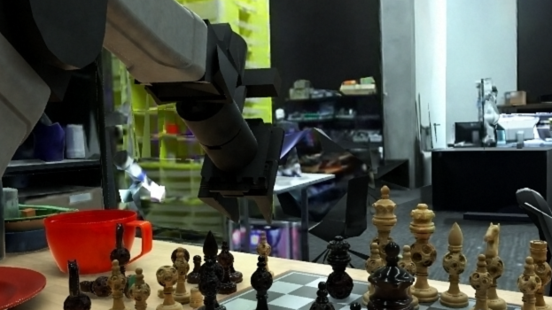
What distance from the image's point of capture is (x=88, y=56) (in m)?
0.275

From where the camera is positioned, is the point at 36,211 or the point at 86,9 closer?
the point at 86,9

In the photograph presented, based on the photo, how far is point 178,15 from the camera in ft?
1.435

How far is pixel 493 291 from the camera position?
0.545 meters

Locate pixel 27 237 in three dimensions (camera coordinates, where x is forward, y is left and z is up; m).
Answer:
(0.971, 0.440, -0.147)

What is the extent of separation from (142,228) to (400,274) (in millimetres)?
585

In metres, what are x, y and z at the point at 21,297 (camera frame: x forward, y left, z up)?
(0.638, 0.296, -0.166)

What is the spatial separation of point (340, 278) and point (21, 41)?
0.440 meters

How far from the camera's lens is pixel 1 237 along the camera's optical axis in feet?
3.007

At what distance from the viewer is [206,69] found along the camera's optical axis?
0.479 metres

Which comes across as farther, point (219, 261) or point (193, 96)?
point (219, 261)

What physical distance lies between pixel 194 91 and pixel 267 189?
0.163m

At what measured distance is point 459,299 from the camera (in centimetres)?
55.9

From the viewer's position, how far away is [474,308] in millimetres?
515

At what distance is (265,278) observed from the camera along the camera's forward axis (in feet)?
1.722

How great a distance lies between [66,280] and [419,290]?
503 mm

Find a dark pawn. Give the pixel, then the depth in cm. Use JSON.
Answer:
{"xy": [212, 284], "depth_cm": 51.5}

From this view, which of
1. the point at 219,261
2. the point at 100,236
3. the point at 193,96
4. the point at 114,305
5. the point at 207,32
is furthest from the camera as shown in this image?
the point at 100,236
